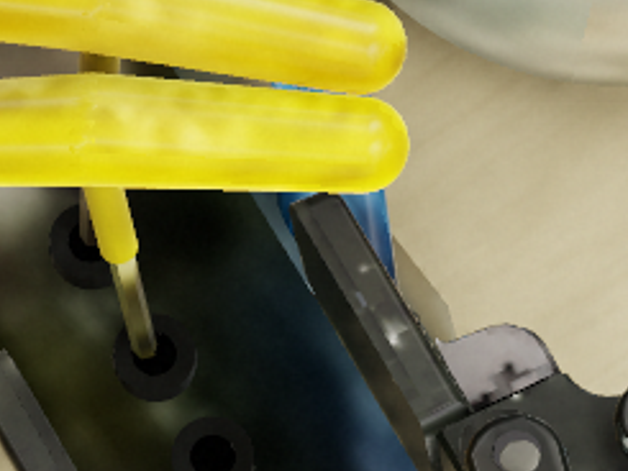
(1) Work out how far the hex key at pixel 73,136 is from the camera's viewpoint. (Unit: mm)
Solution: 549 mm.
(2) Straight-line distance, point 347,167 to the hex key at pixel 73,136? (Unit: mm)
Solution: 32 mm.
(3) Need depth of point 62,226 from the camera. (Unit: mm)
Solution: 628 mm.
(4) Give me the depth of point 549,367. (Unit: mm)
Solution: 579 mm.
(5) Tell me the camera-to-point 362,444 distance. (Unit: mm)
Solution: 633 mm.
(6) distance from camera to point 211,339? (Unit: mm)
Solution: 631 mm.
